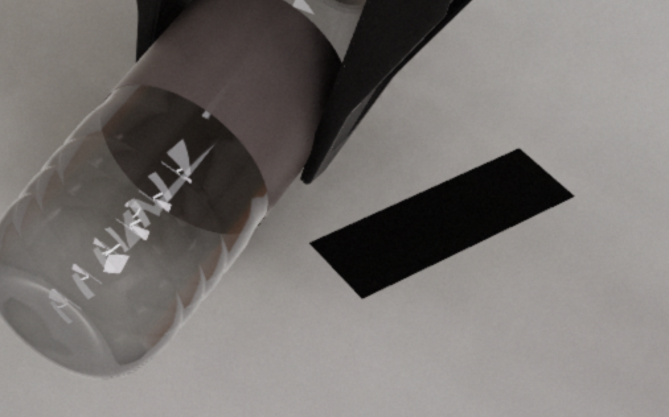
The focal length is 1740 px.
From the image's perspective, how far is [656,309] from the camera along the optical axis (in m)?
0.537

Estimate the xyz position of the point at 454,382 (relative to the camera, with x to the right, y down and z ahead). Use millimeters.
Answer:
(35, 51, 513)

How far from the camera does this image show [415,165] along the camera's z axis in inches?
22.75

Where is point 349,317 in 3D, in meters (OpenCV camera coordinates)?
(0.005, 0.033, 0.530)

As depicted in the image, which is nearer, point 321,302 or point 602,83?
point 321,302

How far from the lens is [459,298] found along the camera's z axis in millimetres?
537

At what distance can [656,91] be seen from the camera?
60.9 cm

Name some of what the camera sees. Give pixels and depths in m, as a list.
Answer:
- clear bottle (68, 289): 0.444 m

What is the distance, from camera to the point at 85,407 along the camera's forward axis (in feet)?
1.645

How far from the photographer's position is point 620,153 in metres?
0.586

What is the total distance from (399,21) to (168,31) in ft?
0.236

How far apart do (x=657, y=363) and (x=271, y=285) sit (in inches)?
4.71

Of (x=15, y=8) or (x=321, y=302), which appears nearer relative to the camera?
(x=321, y=302)

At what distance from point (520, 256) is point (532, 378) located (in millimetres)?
49

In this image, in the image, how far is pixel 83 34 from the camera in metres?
0.618

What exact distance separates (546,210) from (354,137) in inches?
2.75

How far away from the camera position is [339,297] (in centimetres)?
53.5
